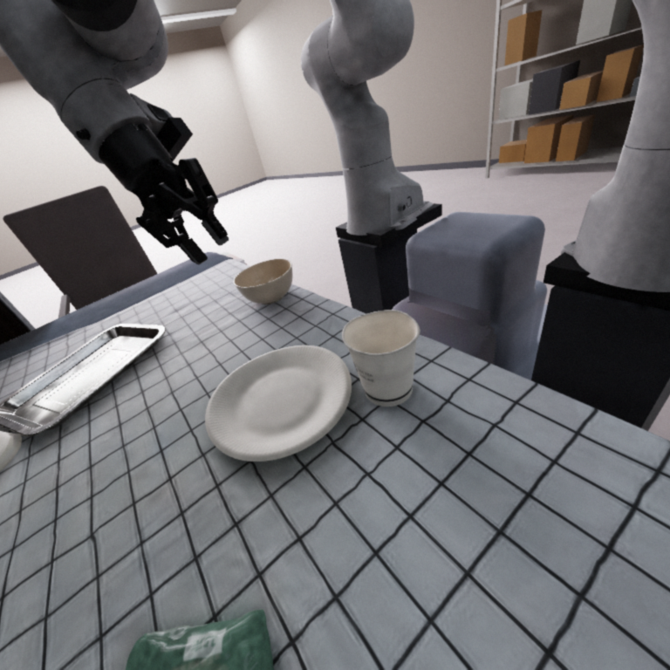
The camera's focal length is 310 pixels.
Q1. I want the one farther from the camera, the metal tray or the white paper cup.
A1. The metal tray

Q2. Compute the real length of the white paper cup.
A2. About 9.8cm

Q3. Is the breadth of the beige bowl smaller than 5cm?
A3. No

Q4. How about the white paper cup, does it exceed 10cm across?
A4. No

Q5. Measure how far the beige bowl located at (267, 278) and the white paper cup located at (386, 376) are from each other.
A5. About 41.4cm

